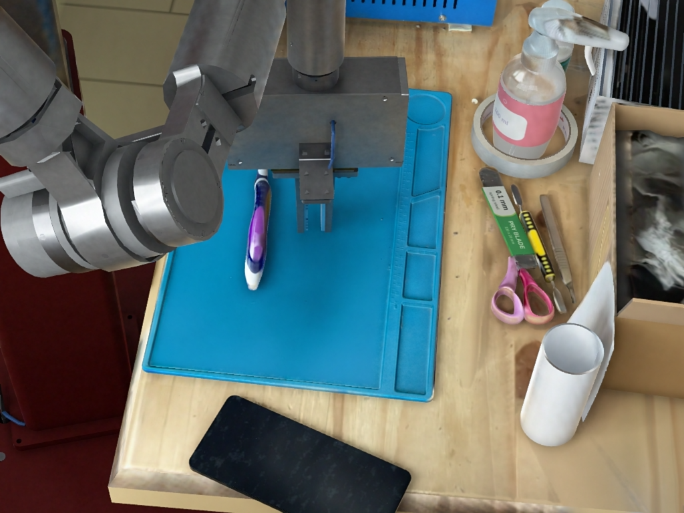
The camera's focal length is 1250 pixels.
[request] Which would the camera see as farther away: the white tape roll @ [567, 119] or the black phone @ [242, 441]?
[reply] the white tape roll
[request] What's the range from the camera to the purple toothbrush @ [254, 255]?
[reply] around 109.0 centimeters
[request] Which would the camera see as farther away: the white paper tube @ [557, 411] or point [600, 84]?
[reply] point [600, 84]
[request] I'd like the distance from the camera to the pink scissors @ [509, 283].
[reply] around 109.2 centimeters
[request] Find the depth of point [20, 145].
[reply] around 66.3 centimeters
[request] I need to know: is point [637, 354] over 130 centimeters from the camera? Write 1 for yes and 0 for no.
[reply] 0
